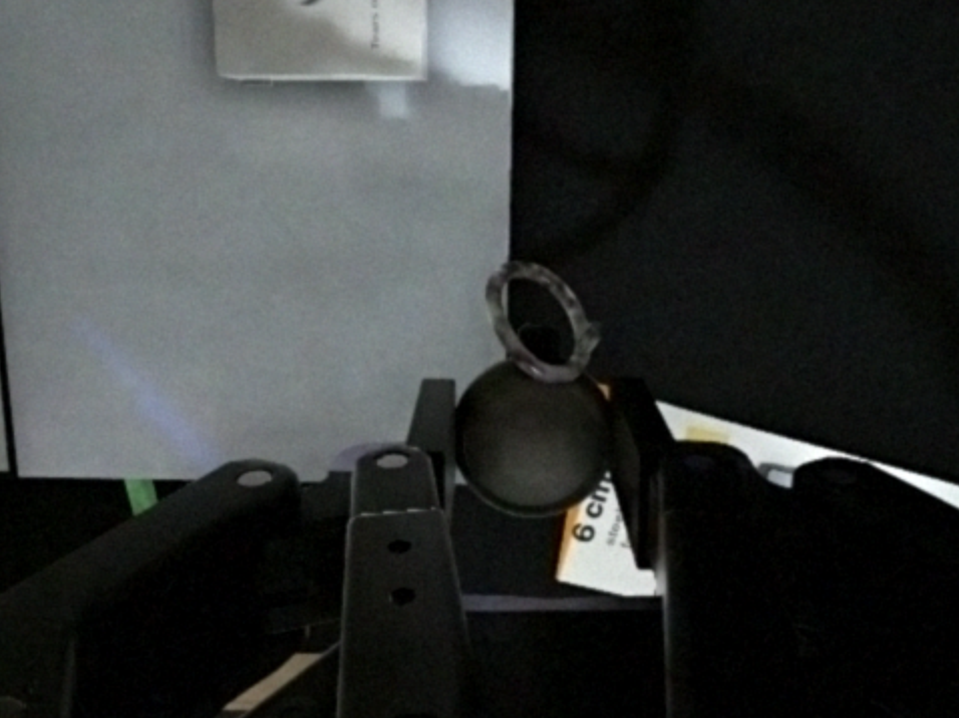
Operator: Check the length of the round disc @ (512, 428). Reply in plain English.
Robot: Roughly 5.2cm.
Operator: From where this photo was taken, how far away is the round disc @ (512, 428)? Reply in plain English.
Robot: About 14.7cm.
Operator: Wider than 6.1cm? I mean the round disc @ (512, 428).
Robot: no
